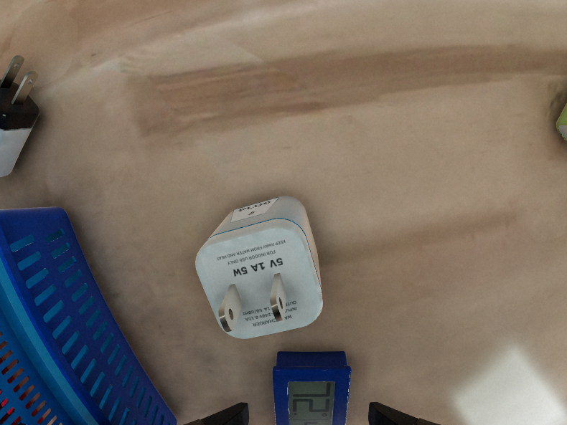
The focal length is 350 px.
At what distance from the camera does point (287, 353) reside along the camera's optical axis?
142mm

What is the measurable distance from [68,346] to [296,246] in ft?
0.49

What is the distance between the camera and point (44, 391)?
0.515ft

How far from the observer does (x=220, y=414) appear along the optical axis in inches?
4.61

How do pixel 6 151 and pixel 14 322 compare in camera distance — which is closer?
pixel 6 151

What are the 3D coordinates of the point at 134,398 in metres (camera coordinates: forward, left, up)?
(0.130, 0.068, -0.083)

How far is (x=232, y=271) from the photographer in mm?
90

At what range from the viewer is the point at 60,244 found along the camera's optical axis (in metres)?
0.12

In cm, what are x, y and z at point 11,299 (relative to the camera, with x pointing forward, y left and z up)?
(8.2, 8.5, -2.6)

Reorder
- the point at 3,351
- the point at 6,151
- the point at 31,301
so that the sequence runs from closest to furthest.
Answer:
the point at 31,301 < the point at 6,151 < the point at 3,351

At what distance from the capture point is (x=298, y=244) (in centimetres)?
8.8

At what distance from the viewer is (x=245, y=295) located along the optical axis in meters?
0.09

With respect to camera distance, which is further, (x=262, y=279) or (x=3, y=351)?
(x=3, y=351)

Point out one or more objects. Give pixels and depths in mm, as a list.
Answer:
- blue box (312, 402): 135 mm
- blue plastic basket (89, 389): 103 mm

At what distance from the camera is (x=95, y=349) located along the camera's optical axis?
119 millimetres

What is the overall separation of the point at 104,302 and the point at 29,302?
57 mm

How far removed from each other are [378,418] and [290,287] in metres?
0.08

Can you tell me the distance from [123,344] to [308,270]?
0.11 metres
